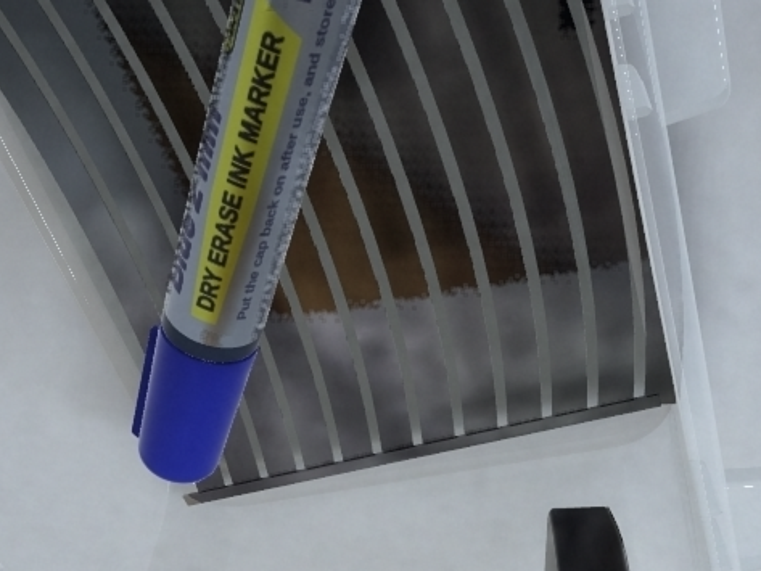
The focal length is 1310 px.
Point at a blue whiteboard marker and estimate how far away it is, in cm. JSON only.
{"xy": [280, 52], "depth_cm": 19.3}
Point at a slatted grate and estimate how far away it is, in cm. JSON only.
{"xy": [473, 367], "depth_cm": 25.5}
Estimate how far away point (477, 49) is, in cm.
21.1
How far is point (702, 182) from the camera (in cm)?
23.0
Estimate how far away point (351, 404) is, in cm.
26.5
